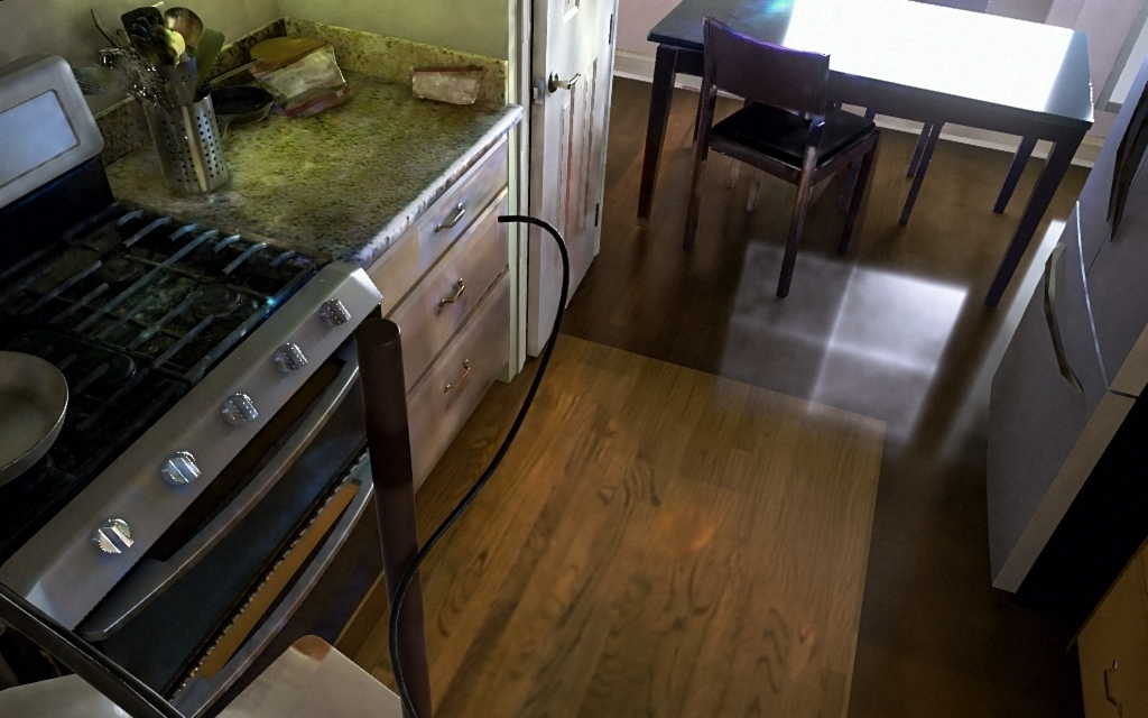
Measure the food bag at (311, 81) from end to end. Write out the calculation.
Real size: about 17.1 cm
Opposite edges: (271, 94), (340, 72)
Apparent size = sqrt((340 - 271)^2 + (94 - 72)^2) = 72 px
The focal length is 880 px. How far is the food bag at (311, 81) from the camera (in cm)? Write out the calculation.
Distance = focal length * real size / apparent size = 880 * 17.1 / 72 = 209.0 cm
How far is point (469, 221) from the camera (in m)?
2.04
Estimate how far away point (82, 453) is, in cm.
122.4
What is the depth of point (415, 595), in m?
0.67
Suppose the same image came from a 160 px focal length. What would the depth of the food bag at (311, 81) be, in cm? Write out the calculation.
Distance = focal length * real size / apparent size = 160 * 17.1 / 72 = 38.0 cm
